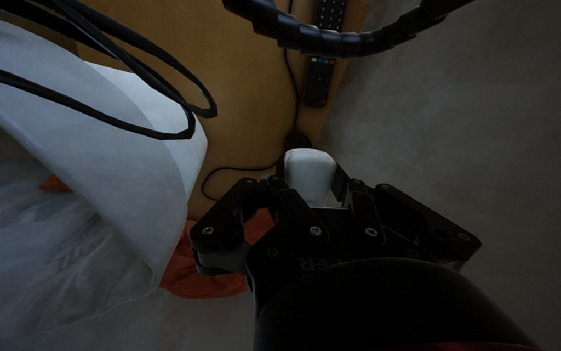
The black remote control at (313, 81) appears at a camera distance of 322 mm.
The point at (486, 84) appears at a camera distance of 155 mm.
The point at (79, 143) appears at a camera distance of 93 mm.
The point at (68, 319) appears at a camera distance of 152 mm.
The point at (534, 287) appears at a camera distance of 113 mm.
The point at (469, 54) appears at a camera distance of 172 mm.
